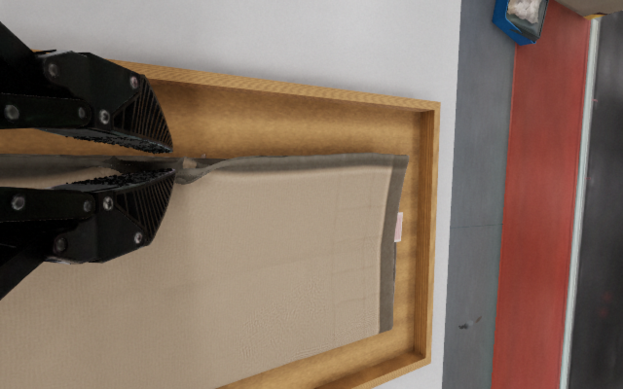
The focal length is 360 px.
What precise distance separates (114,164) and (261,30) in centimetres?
15.0

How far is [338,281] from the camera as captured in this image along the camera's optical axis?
0.31m

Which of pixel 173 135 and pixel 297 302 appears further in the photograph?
pixel 297 302

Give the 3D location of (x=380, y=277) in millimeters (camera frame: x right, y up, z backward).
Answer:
(63, -76, -333)

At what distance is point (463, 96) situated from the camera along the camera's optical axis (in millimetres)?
1643

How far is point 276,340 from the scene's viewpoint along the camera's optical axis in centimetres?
28.1

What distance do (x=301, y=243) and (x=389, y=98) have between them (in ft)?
0.47

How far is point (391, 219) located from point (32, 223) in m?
0.27

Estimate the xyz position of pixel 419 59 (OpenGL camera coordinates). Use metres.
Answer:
(0.106, 0.133, -0.357)

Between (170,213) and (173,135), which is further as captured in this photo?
(173,135)

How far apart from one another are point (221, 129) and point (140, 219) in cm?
11.5

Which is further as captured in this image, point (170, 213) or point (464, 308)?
point (464, 308)

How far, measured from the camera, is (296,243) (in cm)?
27.6

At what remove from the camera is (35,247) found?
102 mm

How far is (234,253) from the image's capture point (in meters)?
0.25

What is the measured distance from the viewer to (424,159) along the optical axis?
1.153ft

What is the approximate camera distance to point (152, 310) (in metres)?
0.22
